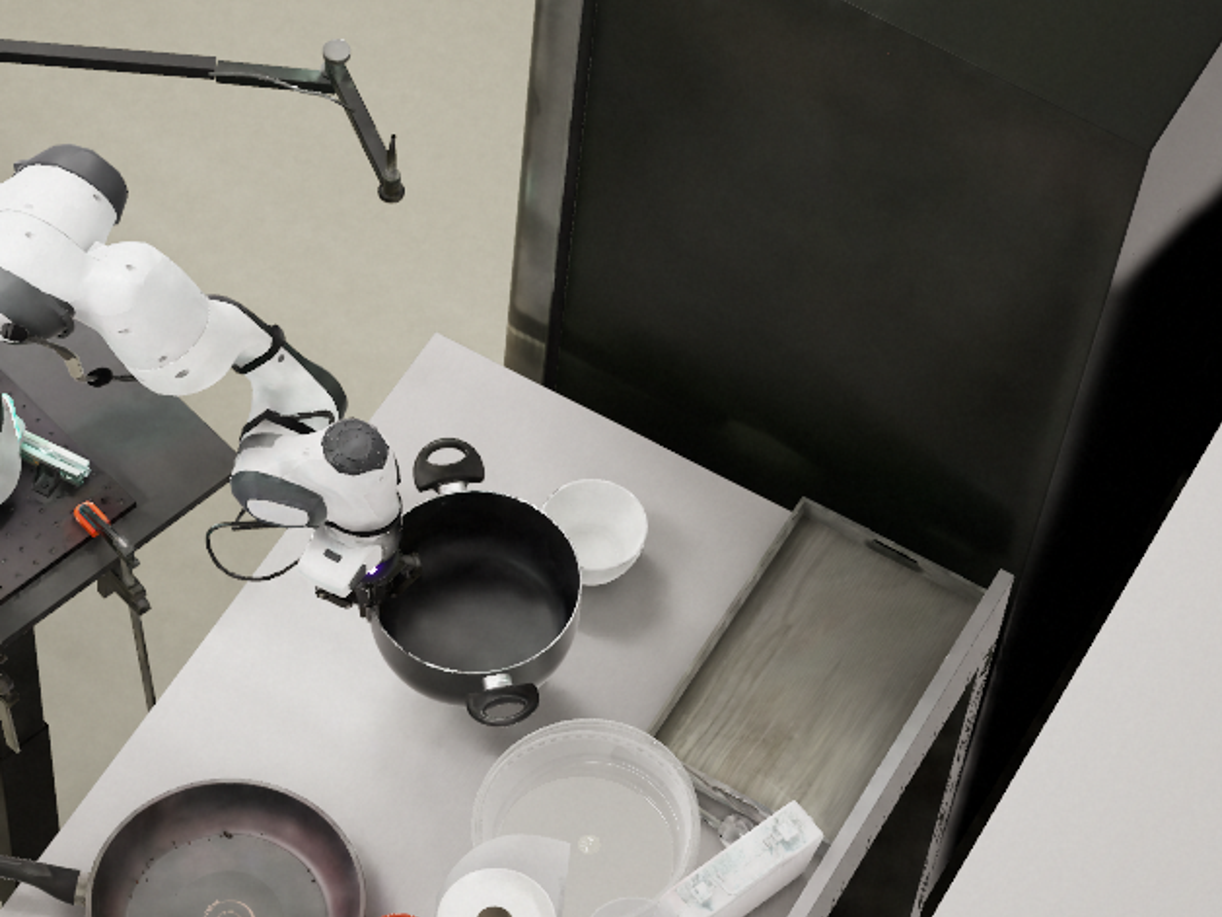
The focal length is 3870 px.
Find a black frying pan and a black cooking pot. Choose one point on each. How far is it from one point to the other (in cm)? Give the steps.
Black frying pan: at (265, 861), depth ~ 442.4 cm
Black cooking pot: at (506, 581), depth ~ 452.4 cm
Gap across the image ~ 41.6 cm
Depth gap = 452.4 - 442.4 = 10.0 cm
Straight-line distance = sqrt(gap across the image**2 + depth gap**2) = sqrt(41.6**2 + 10.0**2) = 42.8 cm
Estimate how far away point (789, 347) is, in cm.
463.9
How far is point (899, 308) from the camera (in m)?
4.470
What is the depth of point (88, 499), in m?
4.534
